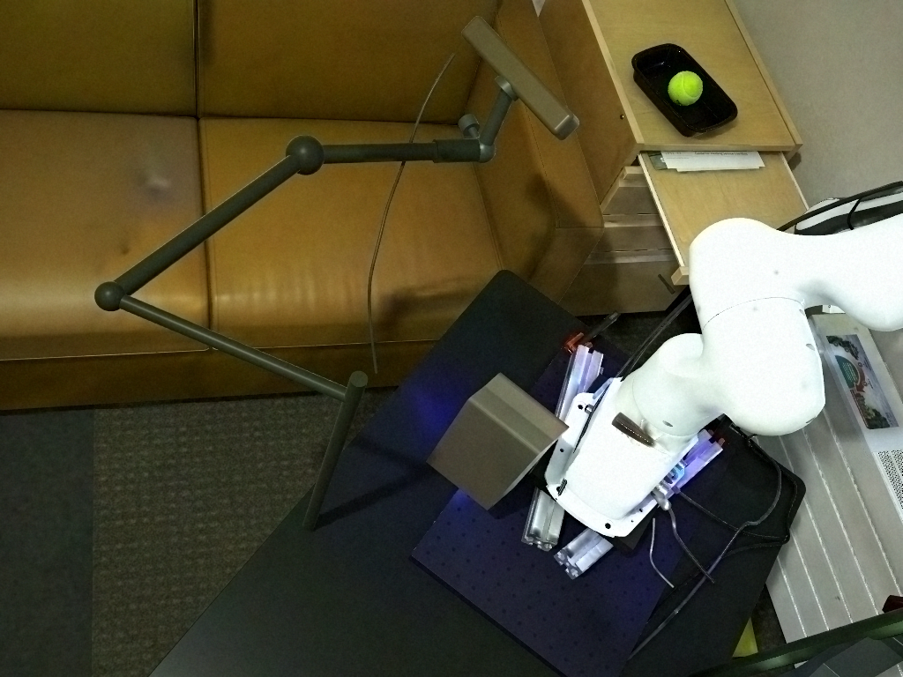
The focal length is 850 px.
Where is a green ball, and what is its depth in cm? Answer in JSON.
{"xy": [687, 92], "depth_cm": 168.9}
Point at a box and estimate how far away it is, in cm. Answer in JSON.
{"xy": [505, 443], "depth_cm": 98.8}
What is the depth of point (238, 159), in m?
1.784
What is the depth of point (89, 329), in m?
1.549
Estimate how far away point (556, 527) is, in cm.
114.8
